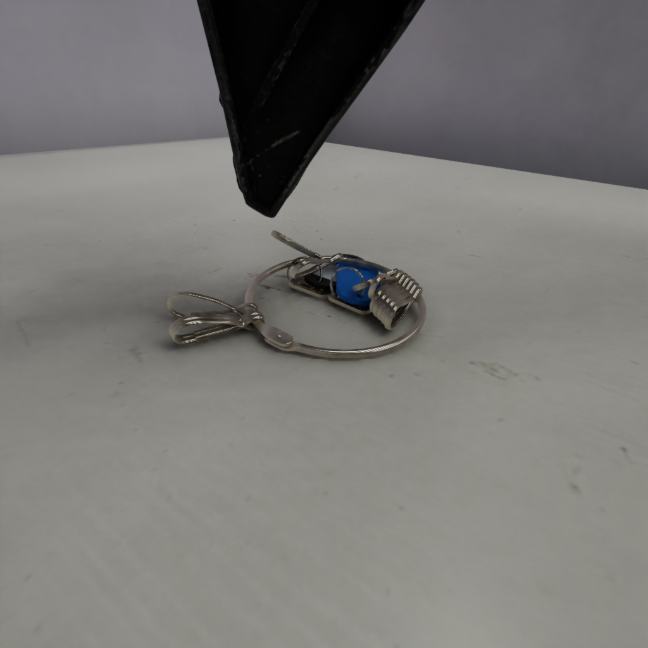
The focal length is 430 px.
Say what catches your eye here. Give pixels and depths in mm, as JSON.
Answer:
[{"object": "silver keyring", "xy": [393, 305], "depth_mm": 182}]

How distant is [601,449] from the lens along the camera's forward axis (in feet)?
0.438

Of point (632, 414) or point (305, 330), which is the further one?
point (305, 330)

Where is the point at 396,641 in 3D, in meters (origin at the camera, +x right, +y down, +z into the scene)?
(0.014, 0.063, 0.085)

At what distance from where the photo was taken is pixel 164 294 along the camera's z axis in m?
0.212

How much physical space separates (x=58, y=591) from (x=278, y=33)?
154 millimetres

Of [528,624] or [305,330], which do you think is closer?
[528,624]

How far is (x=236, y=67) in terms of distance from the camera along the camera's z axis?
0.437 ft

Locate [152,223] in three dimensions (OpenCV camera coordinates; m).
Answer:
(-0.123, -0.073, 0.310)

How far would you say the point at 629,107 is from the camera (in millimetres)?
547

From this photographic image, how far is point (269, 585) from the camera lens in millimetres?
93

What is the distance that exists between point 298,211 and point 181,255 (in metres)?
0.129

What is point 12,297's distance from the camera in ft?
0.663

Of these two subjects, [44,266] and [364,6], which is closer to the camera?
[364,6]

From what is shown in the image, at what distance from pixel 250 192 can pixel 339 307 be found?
0.251 feet

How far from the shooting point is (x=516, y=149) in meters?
0.642

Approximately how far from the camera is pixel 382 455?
0.127 m

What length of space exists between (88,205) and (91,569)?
0.319 meters
